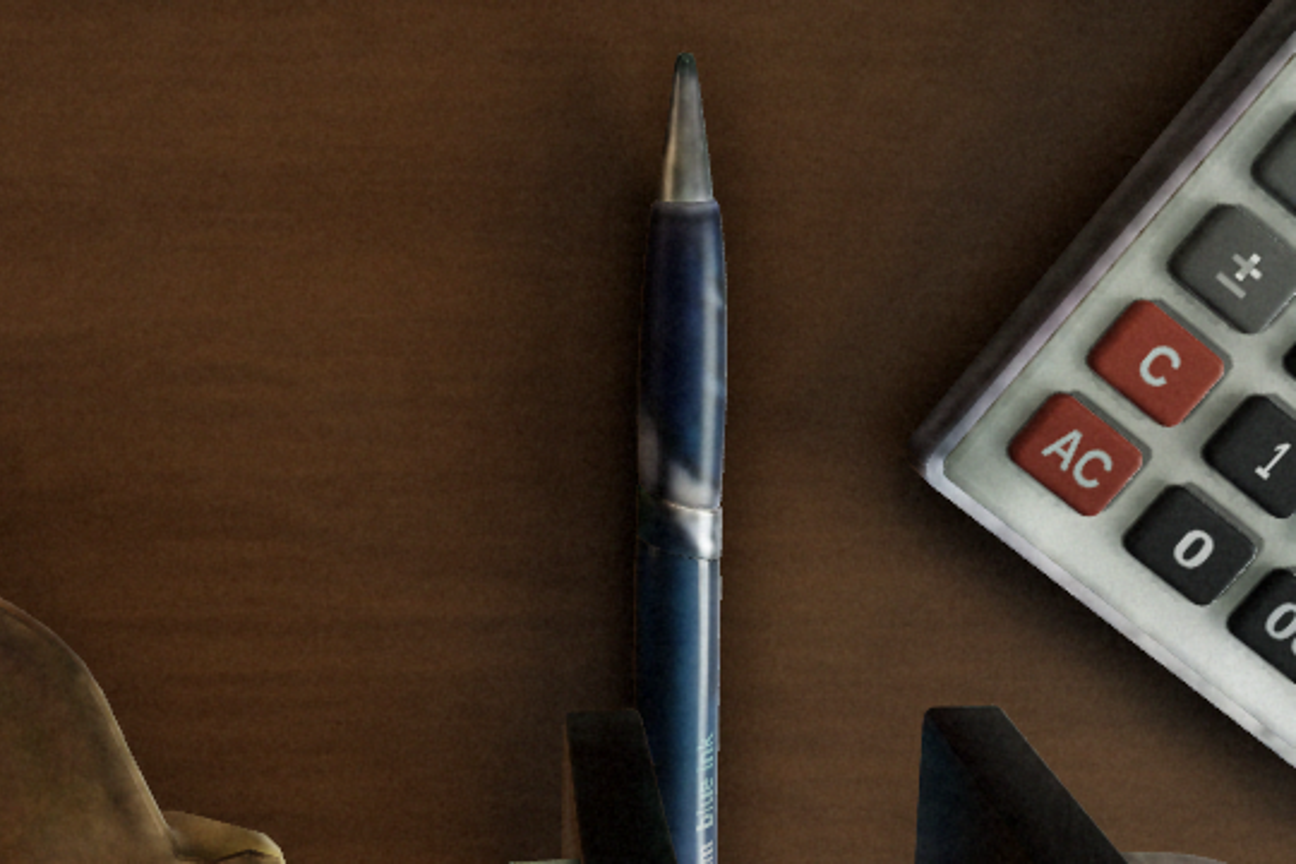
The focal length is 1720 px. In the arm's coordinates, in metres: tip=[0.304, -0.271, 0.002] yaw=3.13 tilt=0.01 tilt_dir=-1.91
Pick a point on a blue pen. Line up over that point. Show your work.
Blue pen: at (682, 740)
Where the gripper would land: (707, 643)
Offset right in the image ≈ -0.003 m
Offset up in the image ≈ -0.013 m
Image right, in the arm's axes = (cos(yaw), sin(yaw)) = (cos(3.13), sin(3.13)) = (-1.000, 0.012)
Image up, in the arm's axes = (-sin(yaw), cos(yaw)) = (-0.012, -1.000)
Move = offset right × image right + offset up × image up = -0.003 × (-1.000, 0.012) + (-0.013) × (-0.012, -1.000) = (0.003, 0.013) m
Goal = tip + move = (0.304, -0.271) + (0.003, 0.013) = (0.307, -0.258) m
Length of the move = √(0.003² + 0.013²) = 0.013 m
Lined up before the move (within 0.02 m)? 0.013 < 0.02, so yes
